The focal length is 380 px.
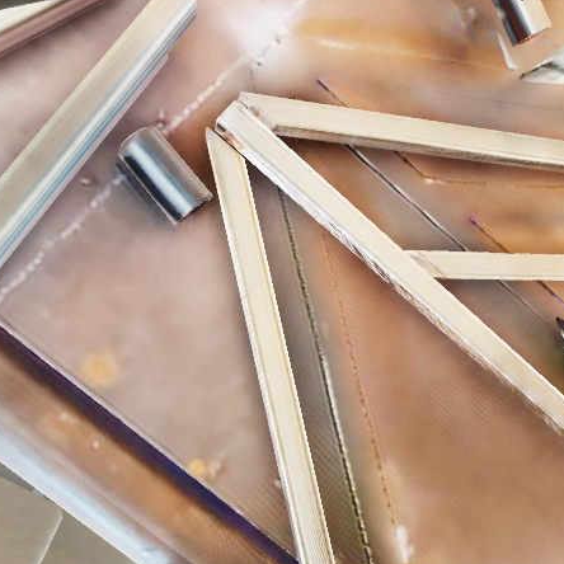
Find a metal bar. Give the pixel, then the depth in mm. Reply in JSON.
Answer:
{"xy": [137, 56], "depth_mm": 120}

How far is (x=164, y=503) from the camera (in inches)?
6.15

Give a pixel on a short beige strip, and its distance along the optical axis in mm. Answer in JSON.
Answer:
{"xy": [512, 267], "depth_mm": 176}

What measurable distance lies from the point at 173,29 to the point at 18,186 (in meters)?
0.075

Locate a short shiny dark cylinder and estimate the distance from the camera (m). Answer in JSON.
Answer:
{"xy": [140, 155], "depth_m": 0.130}

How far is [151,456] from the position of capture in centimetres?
16.1

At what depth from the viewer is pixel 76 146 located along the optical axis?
4.63 inches

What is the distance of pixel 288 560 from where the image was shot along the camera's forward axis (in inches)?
7.03

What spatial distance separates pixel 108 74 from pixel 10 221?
0.190 feet

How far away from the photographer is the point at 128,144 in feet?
0.422

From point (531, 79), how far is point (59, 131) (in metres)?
0.222

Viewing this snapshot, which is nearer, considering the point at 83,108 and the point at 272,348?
the point at 83,108

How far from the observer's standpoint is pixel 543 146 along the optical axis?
178 mm

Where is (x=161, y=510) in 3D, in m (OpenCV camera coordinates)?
(-0.046, 0.084, 0.155)

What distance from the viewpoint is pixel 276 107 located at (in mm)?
145

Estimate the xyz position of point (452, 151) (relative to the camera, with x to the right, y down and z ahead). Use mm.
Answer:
(78, -61, 170)

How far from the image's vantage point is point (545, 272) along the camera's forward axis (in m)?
0.180

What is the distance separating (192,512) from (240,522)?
0.077ft
